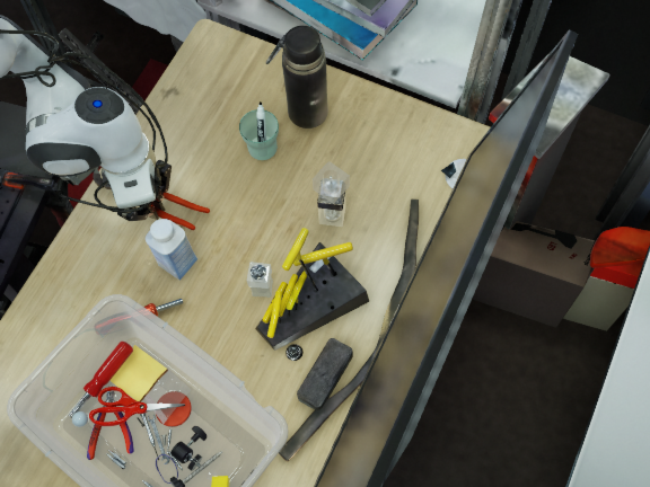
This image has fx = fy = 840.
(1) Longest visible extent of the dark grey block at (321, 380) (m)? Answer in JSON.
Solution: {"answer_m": 0.13}
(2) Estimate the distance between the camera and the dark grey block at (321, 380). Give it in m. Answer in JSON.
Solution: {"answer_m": 1.47}
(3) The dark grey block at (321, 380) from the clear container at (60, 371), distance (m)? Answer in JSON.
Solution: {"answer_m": 0.44}
